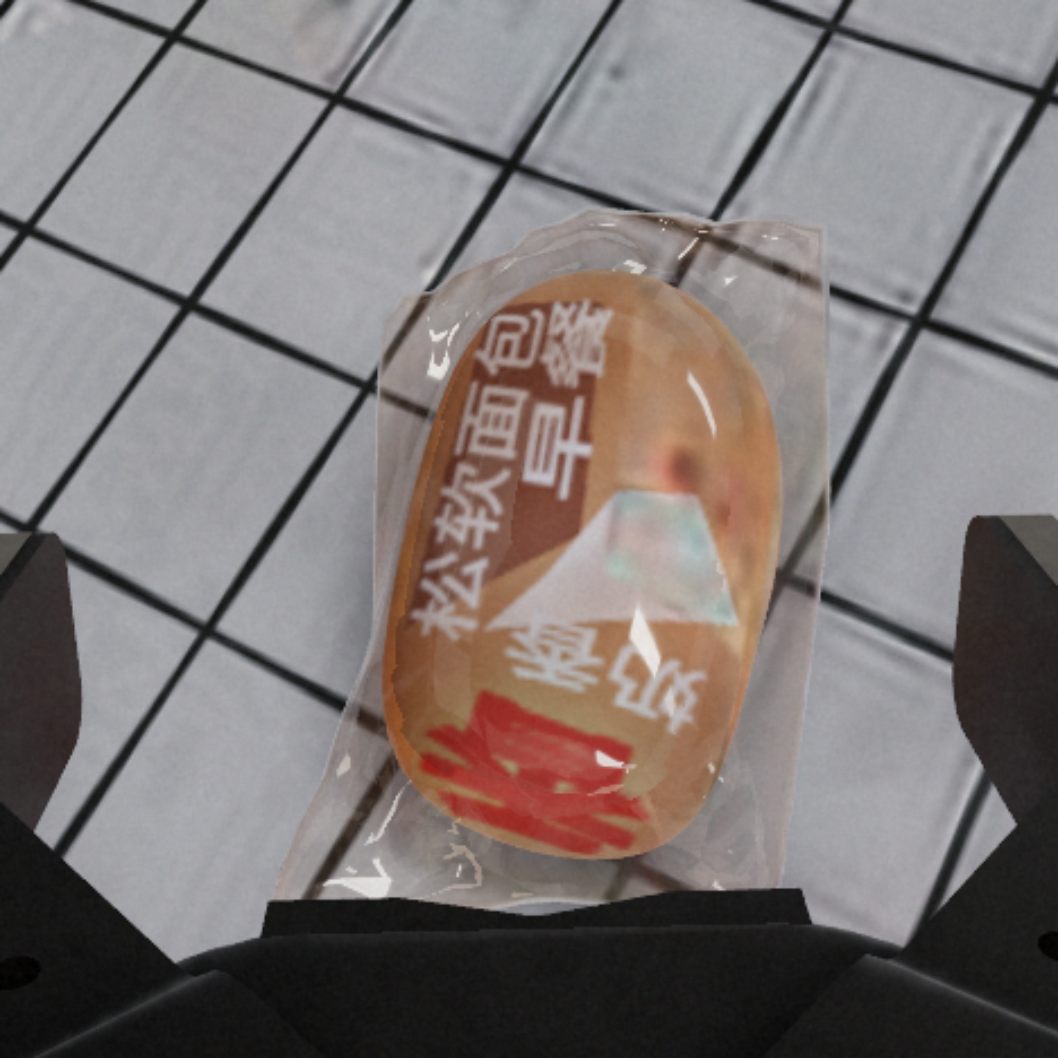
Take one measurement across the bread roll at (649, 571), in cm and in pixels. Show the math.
True size ≈ 6.1 cm
Edges: (373, 536), (820, 594)
Size in the image = √((820 − 373)² + (594 − 536)²) = 451 px
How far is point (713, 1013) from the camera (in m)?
0.079
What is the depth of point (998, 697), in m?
0.139
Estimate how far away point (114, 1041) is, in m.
0.065
